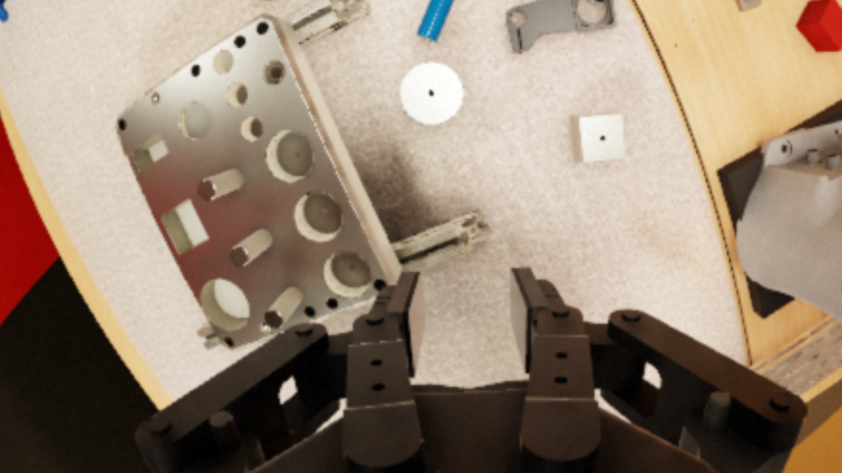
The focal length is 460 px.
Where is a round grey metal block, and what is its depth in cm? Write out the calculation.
Pixel: (436, 85)
Edges: (409, 70), (453, 114)
Size in the image = √((453 - 409)² + (114 - 70)²) = 62 px
Actual size ≈ 4.8 cm
Distance from the camera = focal length · actual size / size in the image = 460 · 4.8 / 62 = 35.6 cm
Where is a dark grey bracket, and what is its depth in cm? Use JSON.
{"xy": [562, 10], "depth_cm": 33.0}
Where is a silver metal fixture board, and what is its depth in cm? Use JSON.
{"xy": [248, 157], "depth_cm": 32.6}
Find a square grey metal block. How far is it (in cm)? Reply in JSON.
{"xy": [601, 131], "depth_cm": 34.3}
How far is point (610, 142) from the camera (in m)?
0.345
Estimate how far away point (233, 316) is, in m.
0.394
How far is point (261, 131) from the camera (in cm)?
33.5
